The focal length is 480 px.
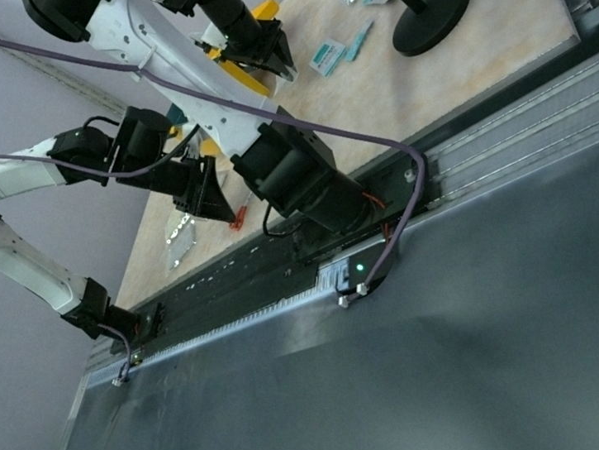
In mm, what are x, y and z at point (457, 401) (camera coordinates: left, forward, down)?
(-120, 383, 135)

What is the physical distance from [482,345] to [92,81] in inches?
56.60

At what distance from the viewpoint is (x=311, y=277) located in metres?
0.596

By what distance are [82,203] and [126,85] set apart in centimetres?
40.8

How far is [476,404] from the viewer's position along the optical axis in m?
0.370

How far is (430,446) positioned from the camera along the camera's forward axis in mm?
383

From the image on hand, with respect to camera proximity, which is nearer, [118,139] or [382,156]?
[382,156]

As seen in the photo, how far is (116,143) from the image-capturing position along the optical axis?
674 mm

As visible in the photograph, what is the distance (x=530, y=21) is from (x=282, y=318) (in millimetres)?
424

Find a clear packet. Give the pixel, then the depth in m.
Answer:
(182, 247), 0.971 m

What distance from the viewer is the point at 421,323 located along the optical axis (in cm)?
44.1

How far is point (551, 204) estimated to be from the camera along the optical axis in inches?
15.59

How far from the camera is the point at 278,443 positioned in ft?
1.680

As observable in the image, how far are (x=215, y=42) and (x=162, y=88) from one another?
0.384 meters

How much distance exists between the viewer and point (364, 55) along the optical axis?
743mm

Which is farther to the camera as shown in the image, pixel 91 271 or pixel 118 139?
pixel 91 271

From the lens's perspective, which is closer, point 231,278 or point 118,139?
point 118,139

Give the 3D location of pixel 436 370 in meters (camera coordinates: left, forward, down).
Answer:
(-0.112, 0.408, 0.119)
